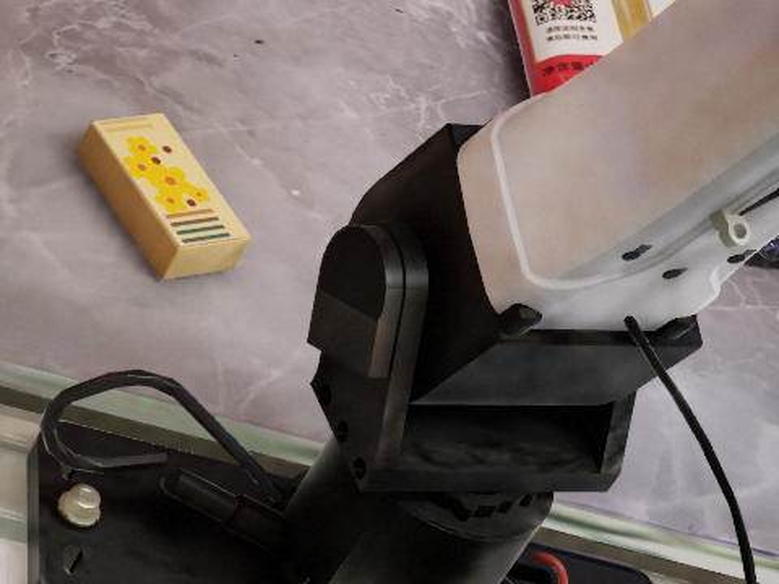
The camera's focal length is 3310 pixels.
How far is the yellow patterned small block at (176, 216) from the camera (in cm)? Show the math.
Physical size ≈ 6.0 cm
Edges: (107, 118), (215, 271)
Size in pixels = sqrt((215 - 107)^2 + (271 - 118)^2) = 187 px
Distance = focal length * physical size / size in pixels = 3310 * 6.0 / 187 = 106.2 cm
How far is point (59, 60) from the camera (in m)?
1.087
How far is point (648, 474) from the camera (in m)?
1.058
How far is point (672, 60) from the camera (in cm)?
80.2
